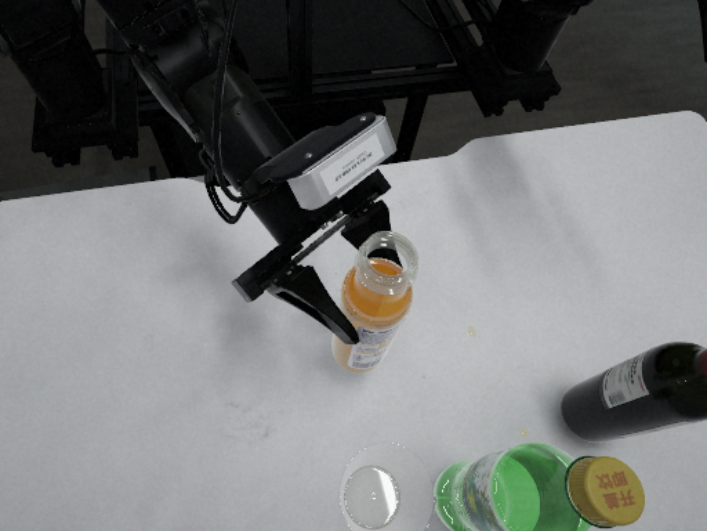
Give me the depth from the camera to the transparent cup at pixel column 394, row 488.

425 mm.

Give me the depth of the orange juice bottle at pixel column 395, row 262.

318 mm.

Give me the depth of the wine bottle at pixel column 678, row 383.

332 mm.

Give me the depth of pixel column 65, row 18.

471 mm.

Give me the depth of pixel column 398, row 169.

615 mm.

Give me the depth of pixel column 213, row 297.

503 mm.

